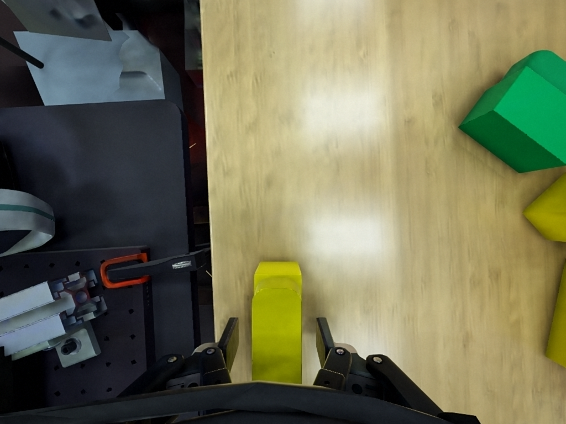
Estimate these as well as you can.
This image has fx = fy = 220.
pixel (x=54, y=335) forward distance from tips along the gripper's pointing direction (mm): 6
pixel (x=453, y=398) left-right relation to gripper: right
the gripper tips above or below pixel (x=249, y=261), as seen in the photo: below
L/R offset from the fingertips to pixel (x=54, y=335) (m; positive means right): -0.177
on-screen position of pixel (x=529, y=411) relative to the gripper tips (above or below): below
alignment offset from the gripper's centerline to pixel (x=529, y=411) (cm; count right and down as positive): [+20.7, +7.3]
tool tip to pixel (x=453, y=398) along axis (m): 0.013
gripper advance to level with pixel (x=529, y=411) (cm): 1.3
